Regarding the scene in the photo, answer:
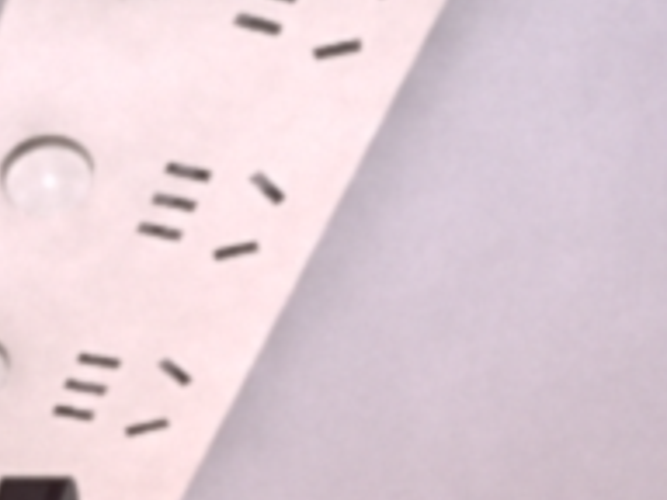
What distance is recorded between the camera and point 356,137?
0.332m

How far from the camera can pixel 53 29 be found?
1.002ft

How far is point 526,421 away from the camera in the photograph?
0.430 metres

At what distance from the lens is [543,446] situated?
17.15 inches

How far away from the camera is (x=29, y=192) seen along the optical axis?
1.052 ft

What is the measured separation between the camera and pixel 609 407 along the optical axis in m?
0.433

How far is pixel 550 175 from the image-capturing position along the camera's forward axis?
388 millimetres

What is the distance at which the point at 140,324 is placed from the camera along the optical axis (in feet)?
1.136
